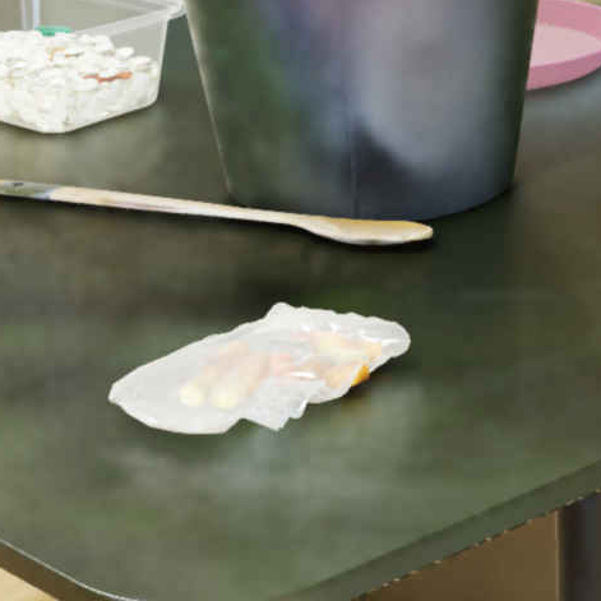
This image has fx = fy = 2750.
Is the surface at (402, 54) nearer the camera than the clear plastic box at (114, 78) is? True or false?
True.
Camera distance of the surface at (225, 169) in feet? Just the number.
5
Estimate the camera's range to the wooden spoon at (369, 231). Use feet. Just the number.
5
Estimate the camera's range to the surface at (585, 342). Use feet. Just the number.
5
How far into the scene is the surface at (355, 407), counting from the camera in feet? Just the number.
4
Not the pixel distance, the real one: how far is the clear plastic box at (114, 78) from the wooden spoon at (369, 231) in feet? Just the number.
1
